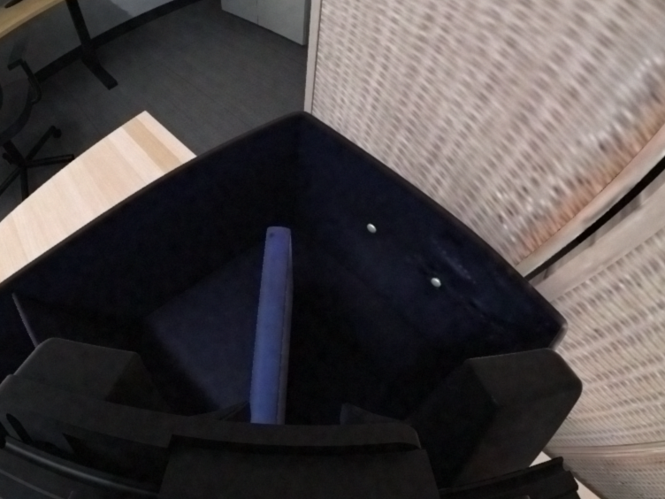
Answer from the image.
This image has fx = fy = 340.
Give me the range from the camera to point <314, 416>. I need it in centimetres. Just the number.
34.1
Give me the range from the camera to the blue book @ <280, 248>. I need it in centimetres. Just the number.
26.8
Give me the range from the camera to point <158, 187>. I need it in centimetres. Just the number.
23.8
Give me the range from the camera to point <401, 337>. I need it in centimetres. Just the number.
39.3
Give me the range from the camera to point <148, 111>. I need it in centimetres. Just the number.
158.0
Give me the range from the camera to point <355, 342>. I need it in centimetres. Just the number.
38.4
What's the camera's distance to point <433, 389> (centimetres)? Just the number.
36.8
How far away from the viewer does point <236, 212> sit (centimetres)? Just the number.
34.1
